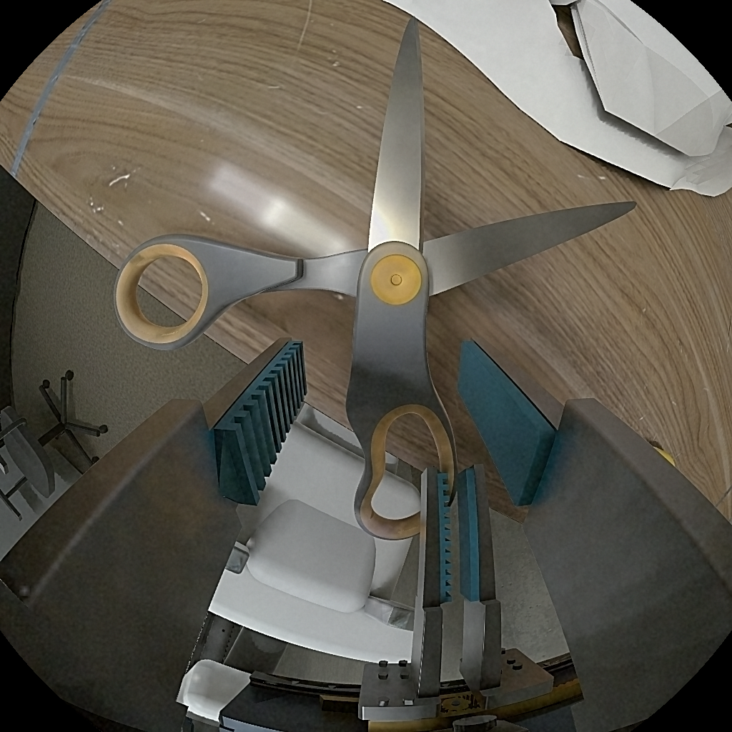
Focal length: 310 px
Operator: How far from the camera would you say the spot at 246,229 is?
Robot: The camera is 0.149 metres from the spot at 246,229.
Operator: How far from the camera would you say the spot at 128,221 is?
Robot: The camera is 0.145 metres from the spot at 128,221.
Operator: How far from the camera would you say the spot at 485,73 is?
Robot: The camera is 0.108 metres from the spot at 485,73.
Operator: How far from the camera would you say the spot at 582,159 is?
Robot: The camera is 0.123 metres from the spot at 582,159.
